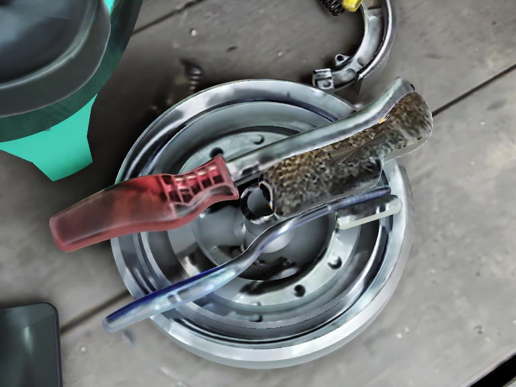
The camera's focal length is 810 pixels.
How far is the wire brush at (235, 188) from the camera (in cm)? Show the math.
Real size ≈ 23.8 cm
Edges: (70, 251), (431, 114)
Size in the image = √((431 − 70)² + (251 − 114)²) = 386 px
Distance from the camera = focal length × real size ÷ size in the image = 810 × 23.8 ÷ 386 = 49.9 cm
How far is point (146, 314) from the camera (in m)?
0.458
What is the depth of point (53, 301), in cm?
50.3
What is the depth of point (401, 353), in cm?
50.8
